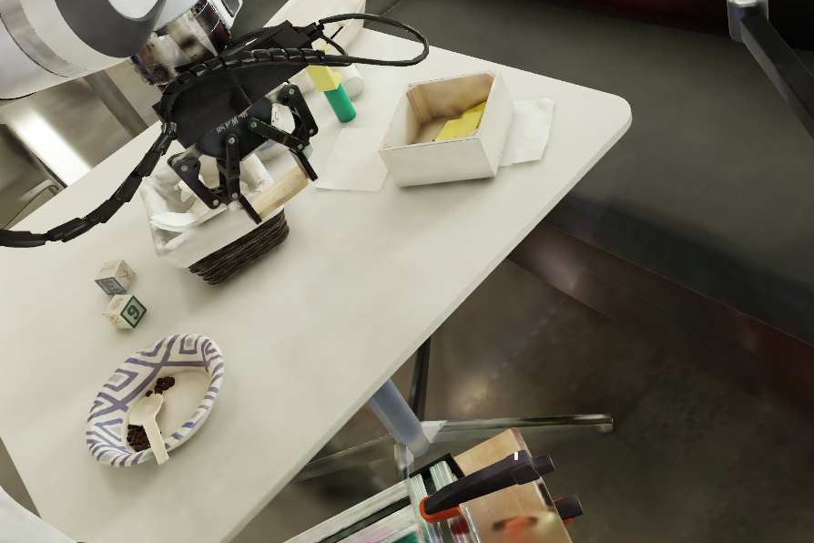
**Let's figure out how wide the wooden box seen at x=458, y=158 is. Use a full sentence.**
The wooden box seen at x=458, y=158 measures 6.2 in across.

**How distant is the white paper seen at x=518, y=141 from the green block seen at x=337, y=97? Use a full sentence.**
The estimated distance from the white paper seen at x=518, y=141 to the green block seen at x=337, y=97 is 11.4 in.

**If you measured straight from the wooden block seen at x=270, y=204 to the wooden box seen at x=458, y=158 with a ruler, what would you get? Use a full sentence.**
The 3D distance between the wooden block seen at x=270, y=204 and the wooden box seen at x=458, y=158 comes to 9.0 in.

